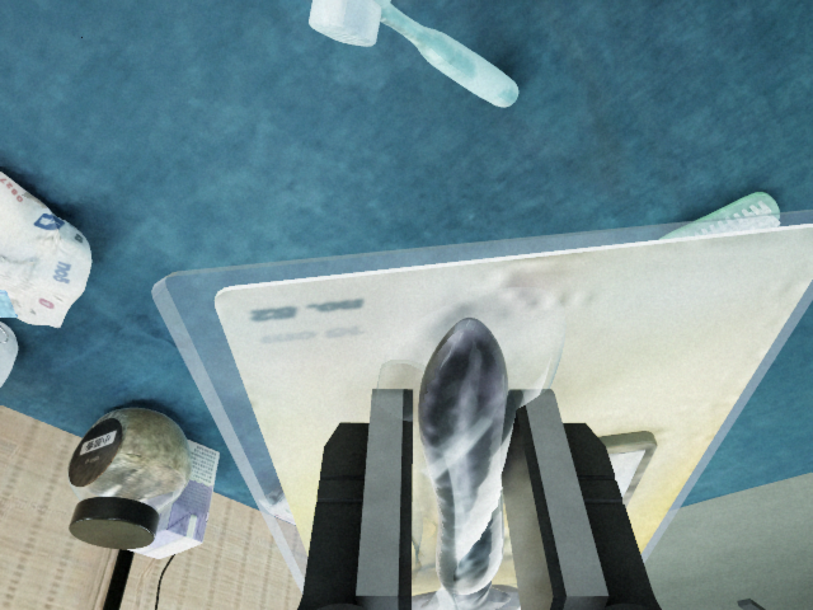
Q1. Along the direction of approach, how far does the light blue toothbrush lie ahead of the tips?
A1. 6.8 in

